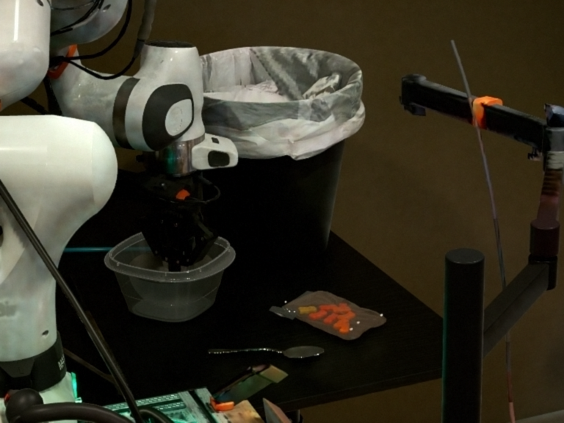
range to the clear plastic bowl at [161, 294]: 2.5 m.
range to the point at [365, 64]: 3.2 m.
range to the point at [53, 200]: 1.9 m.
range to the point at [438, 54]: 3.2 m.
